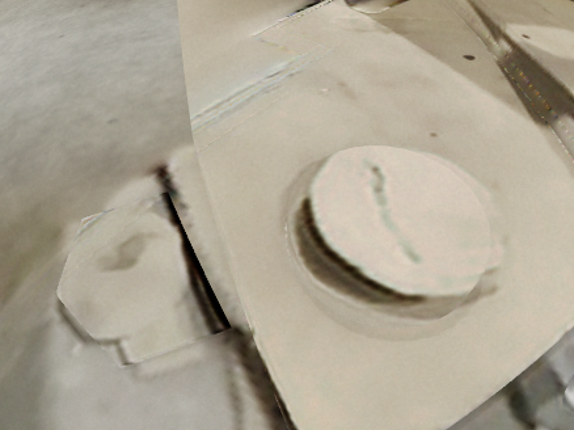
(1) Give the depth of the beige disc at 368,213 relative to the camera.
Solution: 207mm
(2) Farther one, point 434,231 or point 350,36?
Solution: point 350,36
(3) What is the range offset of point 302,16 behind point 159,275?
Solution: 194mm
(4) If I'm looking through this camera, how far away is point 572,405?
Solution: 161mm
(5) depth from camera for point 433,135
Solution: 283mm
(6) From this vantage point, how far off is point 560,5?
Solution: 432mm
